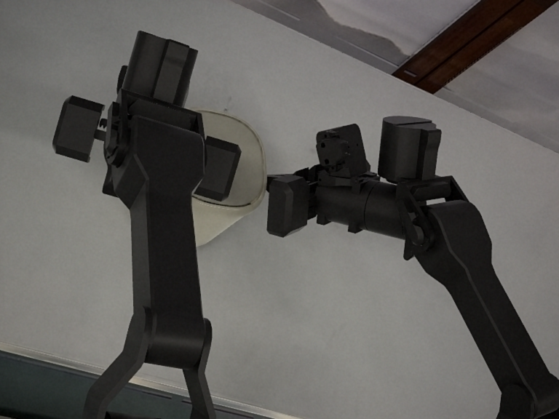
- i need the depth for the spot at 191,185
(1) 134 centimetres
(2) 66 centimetres
- (2) 66 centimetres
- Along the viewing direction, how far away is the spot at 34,100?
(1) 144 centimetres
(2) 102 centimetres
- (2) 102 centimetres
- Let me know the depth of the spot at 486,286.
(1) 136 centimetres
(2) 81 centimetres
- (2) 81 centimetres
- Compute the depth difference, the spot at 57,418 minus the spot at 35,165.
(1) 309 centimetres
(2) 142 centimetres
(3) 30 centimetres
(4) 65 centimetres
- (4) 65 centimetres
- how far between the spot at 57,418 and the spot at 157,349
(1) 82 centimetres
(2) 119 centimetres
- (2) 119 centimetres
- Estimate depth: the spot at 375,343.
(1) 171 centimetres
(2) 114 centimetres
- (2) 114 centimetres
- So how far away from us is the spot at 157,349 in this picture?
(1) 32 centimetres
(2) 55 centimetres
(3) 157 centimetres
(4) 93 centimetres
- (2) 55 centimetres
